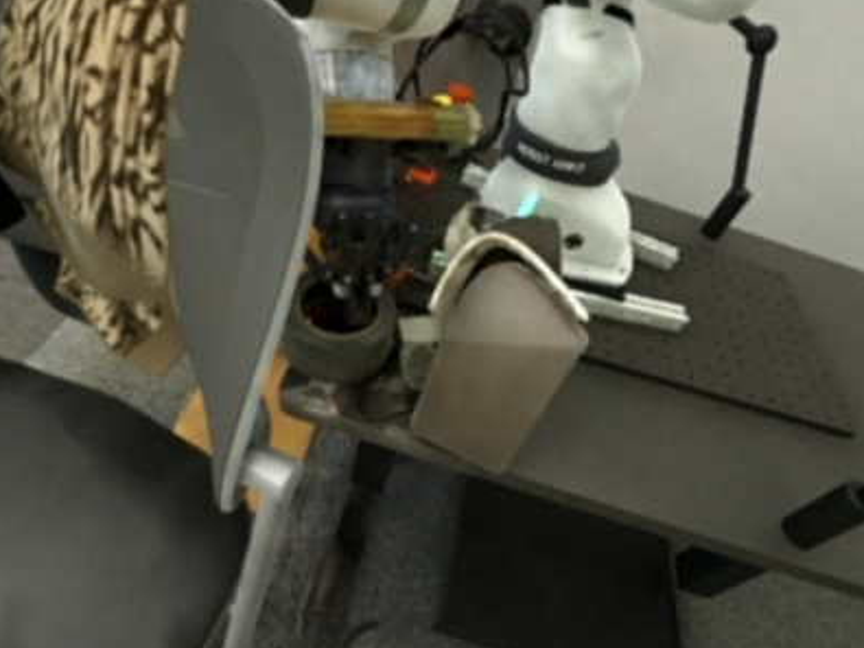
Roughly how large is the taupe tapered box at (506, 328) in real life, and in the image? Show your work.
Actual span ≈ 22.2 cm
Edges: (475, 463), (533, 214)
Span in the image = sqrt((533 - 475)^2 + (463 - 214)^2) = 256 px
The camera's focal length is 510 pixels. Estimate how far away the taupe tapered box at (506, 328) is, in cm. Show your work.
Depth = focal length * actual span / span in the image = 510 * 22.2 / 256 = 44.2 cm
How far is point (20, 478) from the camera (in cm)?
45.5
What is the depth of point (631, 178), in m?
1.295
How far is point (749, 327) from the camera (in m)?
0.698
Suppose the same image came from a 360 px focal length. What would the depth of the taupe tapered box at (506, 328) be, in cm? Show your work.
Depth = focal length * actual span / span in the image = 360 * 22.2 / 256 = 31.2 cm
